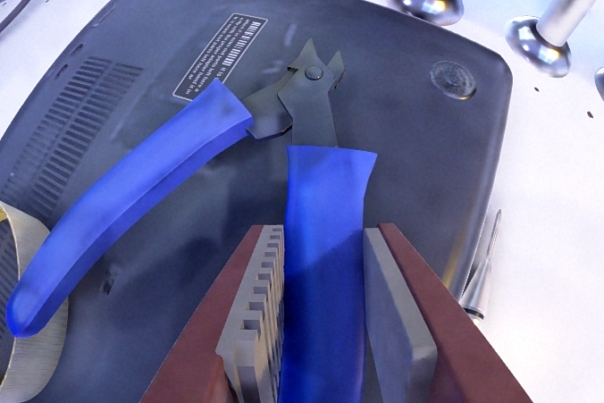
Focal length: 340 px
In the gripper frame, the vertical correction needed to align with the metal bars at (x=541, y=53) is 3.1 inches up.
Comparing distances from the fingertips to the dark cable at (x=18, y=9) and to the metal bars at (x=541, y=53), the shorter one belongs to the metal bars.
